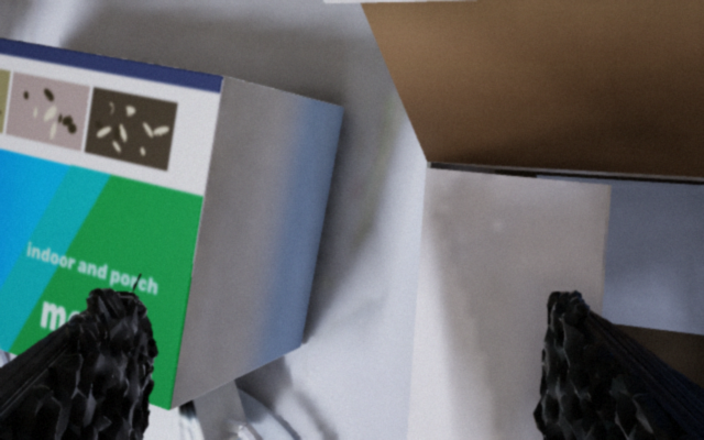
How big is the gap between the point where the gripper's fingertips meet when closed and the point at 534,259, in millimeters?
39

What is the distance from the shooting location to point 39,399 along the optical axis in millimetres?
68

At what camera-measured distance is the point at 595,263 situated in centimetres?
11.3

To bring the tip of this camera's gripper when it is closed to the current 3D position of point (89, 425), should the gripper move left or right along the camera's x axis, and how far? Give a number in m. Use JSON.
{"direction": "left", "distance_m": 0.027}

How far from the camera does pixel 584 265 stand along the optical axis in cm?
11.5

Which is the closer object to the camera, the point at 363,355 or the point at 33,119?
the point at 33,119

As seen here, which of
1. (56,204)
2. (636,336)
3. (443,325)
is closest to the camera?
(443,325)

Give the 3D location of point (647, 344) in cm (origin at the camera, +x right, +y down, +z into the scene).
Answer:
(8.0, 3.4, 20.0)

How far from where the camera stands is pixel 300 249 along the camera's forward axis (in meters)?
0.22

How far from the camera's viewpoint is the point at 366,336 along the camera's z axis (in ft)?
0.76

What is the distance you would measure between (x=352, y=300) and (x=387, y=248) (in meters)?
0.02

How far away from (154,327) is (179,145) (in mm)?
42

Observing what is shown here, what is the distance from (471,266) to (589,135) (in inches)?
1.22

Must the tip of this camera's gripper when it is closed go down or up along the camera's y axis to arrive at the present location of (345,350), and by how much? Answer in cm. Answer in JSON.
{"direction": "down", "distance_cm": 2.6}

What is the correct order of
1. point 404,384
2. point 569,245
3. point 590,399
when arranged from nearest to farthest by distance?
point 590,399 → point 569,245 → point 404,384

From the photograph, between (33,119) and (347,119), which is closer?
(33,119)

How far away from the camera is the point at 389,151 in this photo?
0.23 meters

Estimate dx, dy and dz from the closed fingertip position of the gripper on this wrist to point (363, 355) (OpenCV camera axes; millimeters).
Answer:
(5, 28, 131)

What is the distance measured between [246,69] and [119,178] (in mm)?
82

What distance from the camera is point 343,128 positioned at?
9.11 inches

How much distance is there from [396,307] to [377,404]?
0.03 metres

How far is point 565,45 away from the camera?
105 mm

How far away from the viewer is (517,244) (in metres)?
0.13

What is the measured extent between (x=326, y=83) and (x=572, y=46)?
0.444 feet

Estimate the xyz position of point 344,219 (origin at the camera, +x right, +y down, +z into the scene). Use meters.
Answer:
(-0.002, 0.000, 0.233)

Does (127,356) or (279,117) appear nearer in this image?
(127,356)

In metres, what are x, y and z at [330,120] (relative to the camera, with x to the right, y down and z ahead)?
(-0.006, -0.030, 0.221)
